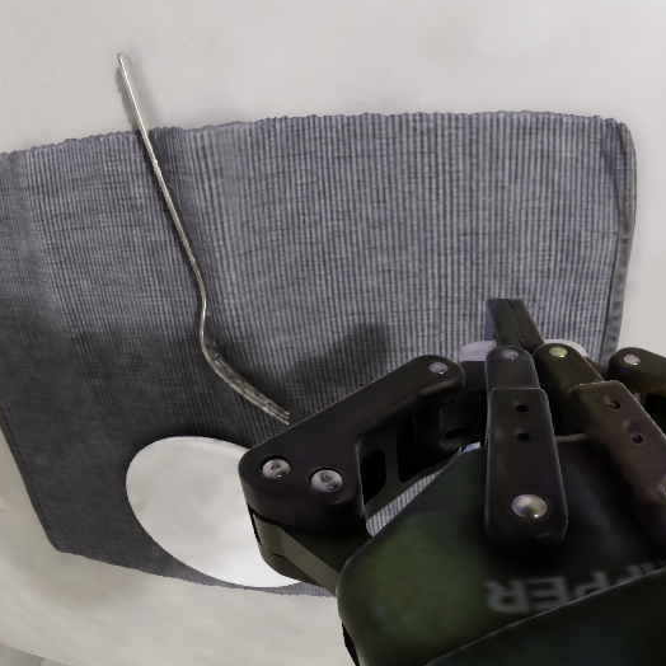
Operator: Of the fork located at 207,336 and the point at 258,440, which lies nearer to the camera?
Robot: The fork located at 207,336
Operator: Need to know the nearer one: the point at 78,449 or the point at 464,351.
Robot: The point at 464,351
Operator: what is distance between the point at 552,65 and the fork located at 207,336
Give it in inches.
Robot: 8.1 inches
Operator: What's the distance between the point at 78,449 and the point at 87,436 (inches)?
Robot: 0.8 inches
Operator: Does the camera see the point at 552,65 from a shorter distance than the point at 87,436?
Robot: Yep
Operator: Based on this photo, what's the distance between the point at 210,600 and the point at 104,170 (inches)?
Robot: 13.5 inches
